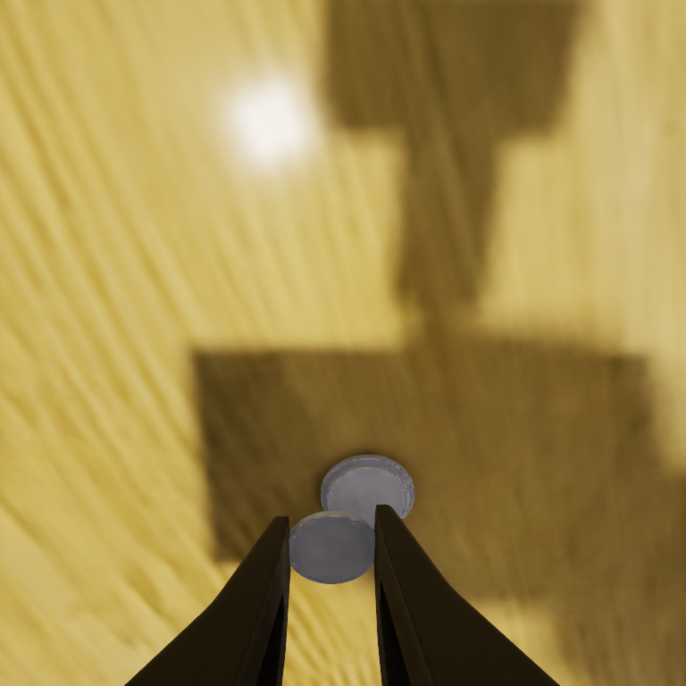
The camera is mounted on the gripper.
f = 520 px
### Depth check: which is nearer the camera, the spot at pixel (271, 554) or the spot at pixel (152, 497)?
For the spot at pixel (271, 554) versus the spot at pixel (152, 497), closer to the camera is the spot at pixel (271, 554).

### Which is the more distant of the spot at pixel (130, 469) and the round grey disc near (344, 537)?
Looking at the spot at pixel (130, 469) and the round grey disc near (344, 537), the one further back is the spot at pixel (130, 469).

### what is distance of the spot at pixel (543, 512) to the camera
The photo places the spot at pixel (543, 512) at a depth of 14.7 cm.

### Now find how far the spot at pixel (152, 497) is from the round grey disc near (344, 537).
The distance separating the round grey disc near (344, 537) and the spot at pixel (152, 497) is roughly 6.4 cm.

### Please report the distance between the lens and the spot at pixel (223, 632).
Seen from the camera, the spot at pixel (223, 632) lies at a depth of 6.8 cm.

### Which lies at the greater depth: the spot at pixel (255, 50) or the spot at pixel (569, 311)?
Between the spot at pixel (569, 311) and the spot at pixel (255, 50), the one that lies farther from the camera is the spot at pixel (569, 311).

